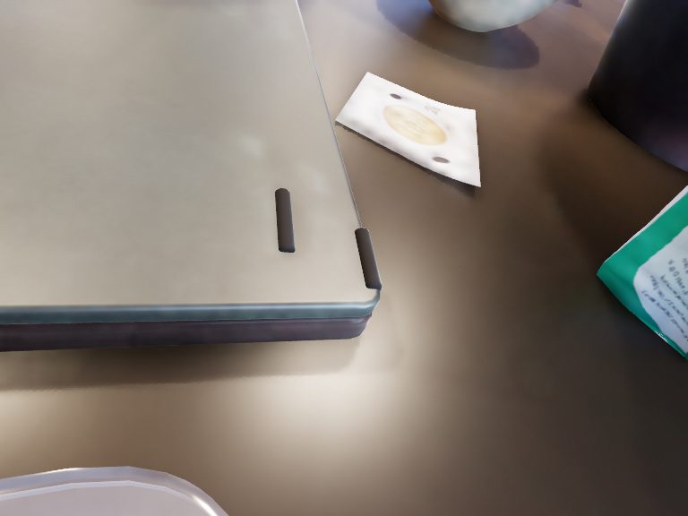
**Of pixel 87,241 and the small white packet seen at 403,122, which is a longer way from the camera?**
The small white packet seen at 403,122.

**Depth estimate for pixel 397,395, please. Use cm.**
16.7 centimetres.

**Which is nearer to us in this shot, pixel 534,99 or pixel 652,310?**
Pixel 652,310.

